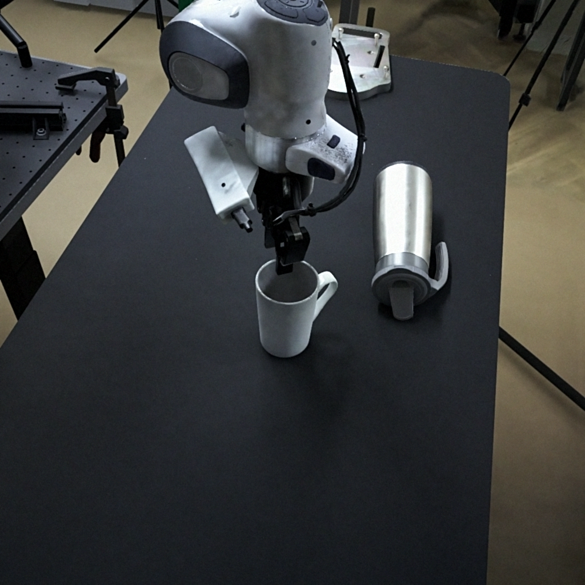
Checking the spot at 93,159 against the tall lidded container at 408,240, the one with less depth is the tall lidded container at 408,240.
From the lens, the white mug at 281,329 is about 0.90 m away.
The spot at 255,224 is at a depth of 1.14 m.
Along the viewing axis, the spot at 372,98 lies beyond the spot at 351,508 by 0.58 m.
The camera's distance to the spot at 435,281 is greater than its distance to the spot at 291,193 by 0.25 m.
The camera is separated from the spot at 466,335 by 1.00 m.
